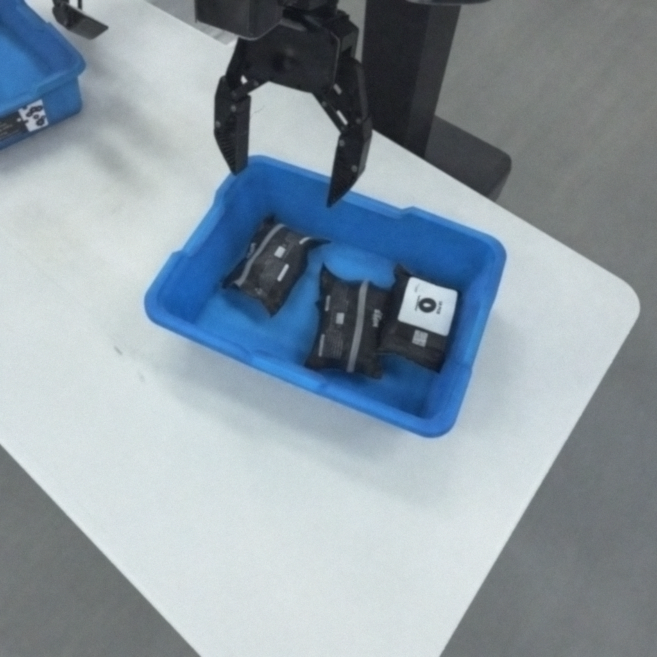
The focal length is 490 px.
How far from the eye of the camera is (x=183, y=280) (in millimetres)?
517

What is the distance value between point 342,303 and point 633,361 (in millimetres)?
1204

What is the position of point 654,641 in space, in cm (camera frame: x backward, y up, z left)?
(-107.6, -68.4, -71.2)

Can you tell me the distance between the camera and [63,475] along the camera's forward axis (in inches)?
18.81

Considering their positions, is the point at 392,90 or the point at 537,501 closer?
the point at 392,90

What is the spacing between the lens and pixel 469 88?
1916mm

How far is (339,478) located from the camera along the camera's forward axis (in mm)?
484

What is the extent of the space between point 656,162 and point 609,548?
136.0cm

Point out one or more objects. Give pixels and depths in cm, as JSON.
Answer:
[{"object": "black packet", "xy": [264, 282], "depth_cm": 54.7}]

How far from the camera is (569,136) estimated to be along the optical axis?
180.9 cm

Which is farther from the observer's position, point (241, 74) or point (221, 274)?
point (221, 274)

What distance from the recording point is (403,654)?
1.374 feet

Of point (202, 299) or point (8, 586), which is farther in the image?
point (8, 586)

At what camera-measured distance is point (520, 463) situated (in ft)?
1.63

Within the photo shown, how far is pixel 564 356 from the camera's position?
0.55m

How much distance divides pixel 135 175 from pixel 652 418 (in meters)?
1.37

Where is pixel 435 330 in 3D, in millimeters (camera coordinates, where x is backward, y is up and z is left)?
(-512, -2, -112)

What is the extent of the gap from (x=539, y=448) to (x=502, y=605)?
79.4 cm
